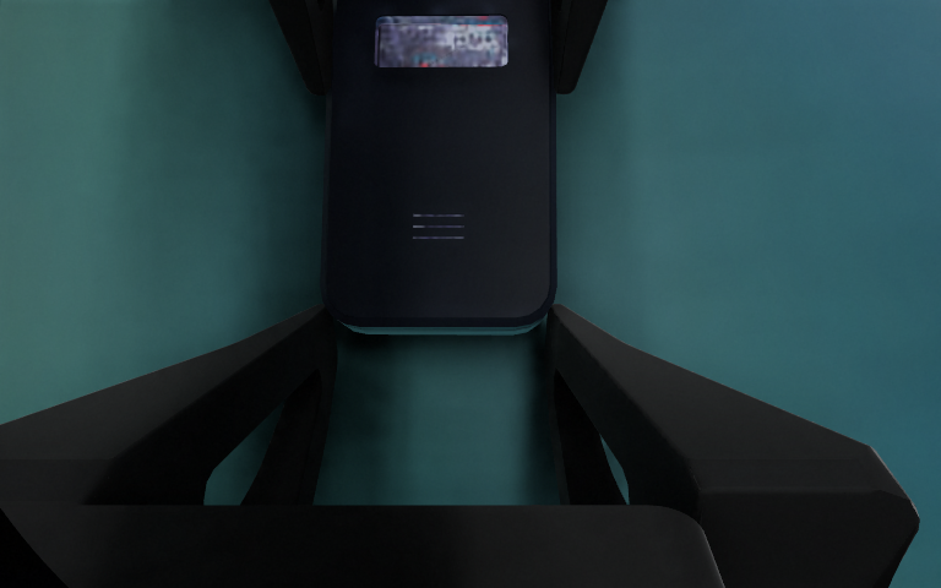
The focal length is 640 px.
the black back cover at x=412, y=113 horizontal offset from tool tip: Left: 0.6 cm
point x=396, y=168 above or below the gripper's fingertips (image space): Above
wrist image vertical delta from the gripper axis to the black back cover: Up: 3.9 cm
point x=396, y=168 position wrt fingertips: Left: 0.9 cm, then up: 3.0 cm, then forward: 1.3 cm
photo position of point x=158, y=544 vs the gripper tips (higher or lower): Lower
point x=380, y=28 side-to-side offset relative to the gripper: Left: 1.3 cm
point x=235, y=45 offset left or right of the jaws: Left: 5.0 cm
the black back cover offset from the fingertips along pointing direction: 2.1 cm
